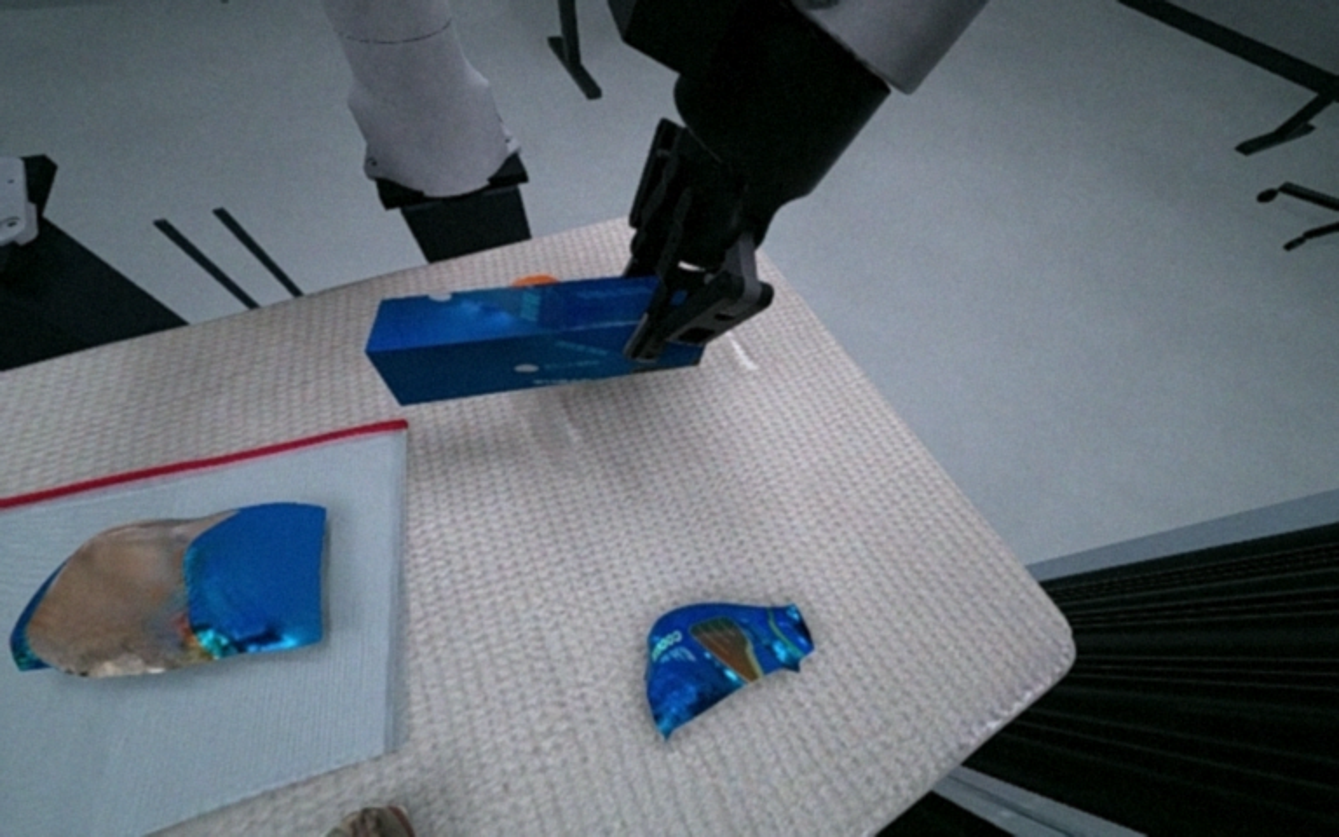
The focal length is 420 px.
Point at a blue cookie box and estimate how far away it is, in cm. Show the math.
Position in the image: (527, 347)
Edge pixels: (367, 356), (637, 319)
Apparent size = √((637 - 367)² + (356 - 319)²) = 273 px
Actual size ≈ 14.5 cm
Distance from the camera = focal length × actual size / apparent size = 420 × 14.5 / 273 = 22.3 cm
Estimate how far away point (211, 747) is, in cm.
25.2
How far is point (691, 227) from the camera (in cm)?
19.6
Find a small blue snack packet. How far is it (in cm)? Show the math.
Position in the image: (771, 639)
Edge pixels: (646, 687), (798, 608)
Apparent size = √((798 - 646)² + (687 - 608)²) = 171 px
Actual size ≈ 11.6 cm
Distance from the camera = focal length × actual size / apparent size = 420 × 11.6 / 171 = 28.5 cm
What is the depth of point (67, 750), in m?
0.247
